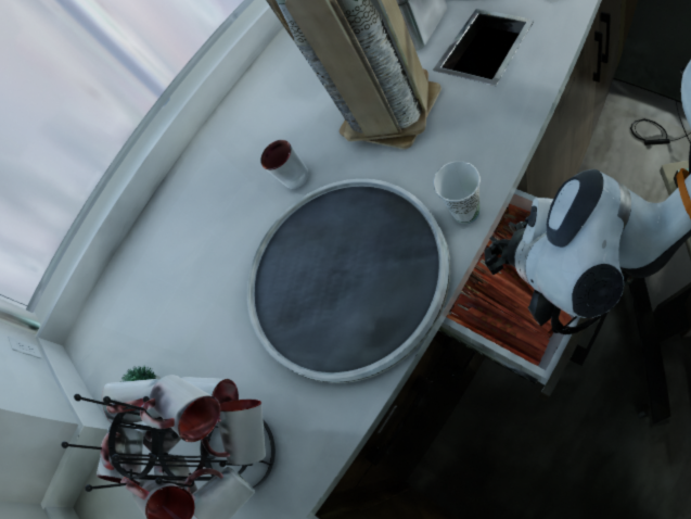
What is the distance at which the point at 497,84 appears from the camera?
38.33 inches

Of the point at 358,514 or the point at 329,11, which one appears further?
the point at 358,514

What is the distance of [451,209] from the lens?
0.817 m

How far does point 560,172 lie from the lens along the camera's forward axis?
124.8cm

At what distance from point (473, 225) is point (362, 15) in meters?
0.470

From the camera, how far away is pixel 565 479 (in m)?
1.273

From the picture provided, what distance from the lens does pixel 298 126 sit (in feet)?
3.882

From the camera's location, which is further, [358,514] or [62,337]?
[62,337]

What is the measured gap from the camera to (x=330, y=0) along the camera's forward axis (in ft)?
2.155

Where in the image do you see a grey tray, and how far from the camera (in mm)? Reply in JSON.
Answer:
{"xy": [319, 304], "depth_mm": 911}

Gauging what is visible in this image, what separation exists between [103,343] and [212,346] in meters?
0.460

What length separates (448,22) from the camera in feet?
3.687

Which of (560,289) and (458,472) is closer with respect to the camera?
(560,289)

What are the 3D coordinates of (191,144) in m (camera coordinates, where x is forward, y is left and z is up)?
(1.366, 0.522, 0.384)

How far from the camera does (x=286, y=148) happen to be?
3.451 feet

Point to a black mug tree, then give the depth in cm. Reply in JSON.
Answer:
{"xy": [156, 452], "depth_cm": 59.7}

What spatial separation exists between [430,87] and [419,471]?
1.331 m

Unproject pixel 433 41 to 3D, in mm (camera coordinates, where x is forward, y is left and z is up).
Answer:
(1114, -252, 621)

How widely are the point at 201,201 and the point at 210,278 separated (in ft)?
0.882

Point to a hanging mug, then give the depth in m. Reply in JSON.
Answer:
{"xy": [219, 510], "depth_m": 0.663}
